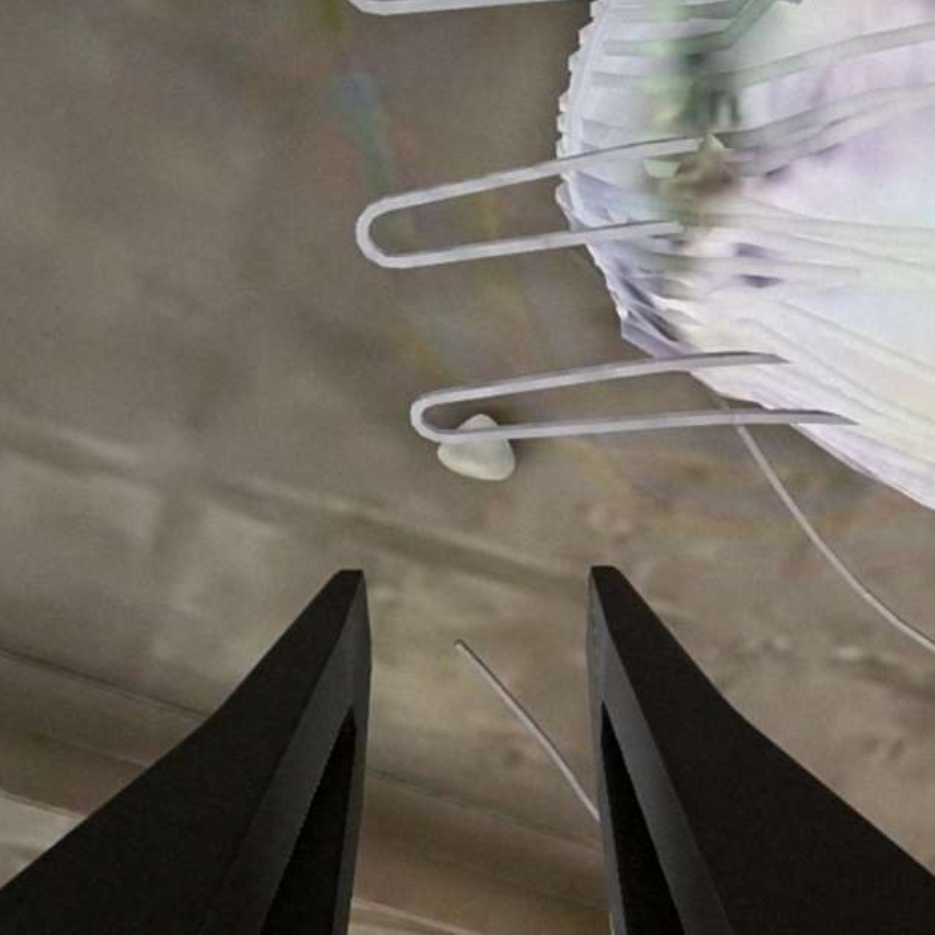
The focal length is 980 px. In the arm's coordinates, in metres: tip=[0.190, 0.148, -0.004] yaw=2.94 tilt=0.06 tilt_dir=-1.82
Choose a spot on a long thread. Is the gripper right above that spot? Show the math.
Long thread: at (835, 559)
Where the gripper would land: (478, 484)
Error right in the picture ≈ 0.051 m
Error up in the picture ≈ -0.012 m
Picture right, in the arm's axes = (cos(yaw), sin(yaw)) = (cos(2.94), sin(2.94)) = (-0.980, 0.200)
Picture up, in the arm's axes = (-sin(yaw), cos(yaw)) = (-0.200, -0.980)
Move = error right * picture right + error up * picture up = 0.051 * (-0.980, 0.200) + (-0.012) * (-0.200, -0.980) = (-0.048, 0.022) m
Target = tip + move = (0.190, 0.148) + (-0.048, 0.022) = (0.142, 0.170) m
Distance to move = sqrt((-0.048)^2 + 0.022^2) = 0.053 m
Lined up (within 0.02 m)? 0.053 >= 0.02, so no
